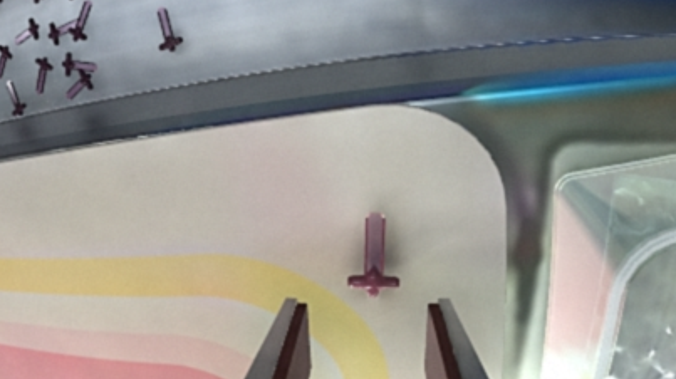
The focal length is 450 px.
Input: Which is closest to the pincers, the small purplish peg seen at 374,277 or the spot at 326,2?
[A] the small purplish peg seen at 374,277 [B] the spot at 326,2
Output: [A]
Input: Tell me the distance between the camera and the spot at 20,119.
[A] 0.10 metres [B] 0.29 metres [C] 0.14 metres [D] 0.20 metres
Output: [B]
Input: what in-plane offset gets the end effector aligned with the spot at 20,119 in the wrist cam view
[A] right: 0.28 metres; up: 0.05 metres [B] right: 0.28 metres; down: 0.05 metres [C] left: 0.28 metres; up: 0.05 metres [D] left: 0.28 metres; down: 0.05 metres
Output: [C]
